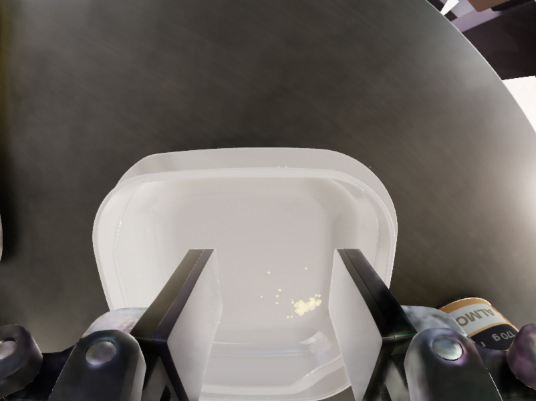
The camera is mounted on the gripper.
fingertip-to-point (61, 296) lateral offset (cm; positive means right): -11.4
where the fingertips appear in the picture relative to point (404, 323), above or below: above
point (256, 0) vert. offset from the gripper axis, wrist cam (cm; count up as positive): 9.3
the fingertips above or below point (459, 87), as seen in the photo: below
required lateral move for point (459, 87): right
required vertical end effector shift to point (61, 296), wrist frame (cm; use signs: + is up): -3.3
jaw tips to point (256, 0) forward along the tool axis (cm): 2.8
